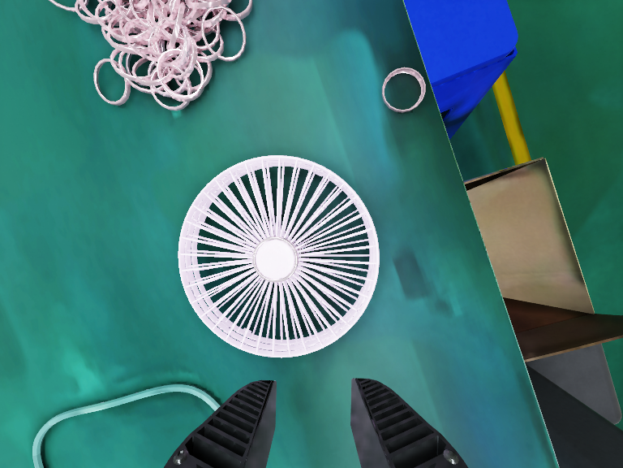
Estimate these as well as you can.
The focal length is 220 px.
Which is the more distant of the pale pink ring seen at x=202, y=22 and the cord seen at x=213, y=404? The cord.
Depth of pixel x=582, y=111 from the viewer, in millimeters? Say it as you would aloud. Eight hundred forty-nine millimetres.
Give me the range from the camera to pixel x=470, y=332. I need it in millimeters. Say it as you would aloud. One hundred seventy-one millimetres.
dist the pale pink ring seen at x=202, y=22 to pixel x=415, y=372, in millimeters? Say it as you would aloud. Three hundred seven millimetres.
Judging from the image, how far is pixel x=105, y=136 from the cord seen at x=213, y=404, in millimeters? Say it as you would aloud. Two hundred thirty-six millimetres.
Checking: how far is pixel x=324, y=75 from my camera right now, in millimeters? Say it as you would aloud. One hundred sixty-eight millimetres.
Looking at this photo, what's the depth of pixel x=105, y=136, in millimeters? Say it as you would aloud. One hundred seventy-nine millimetres.
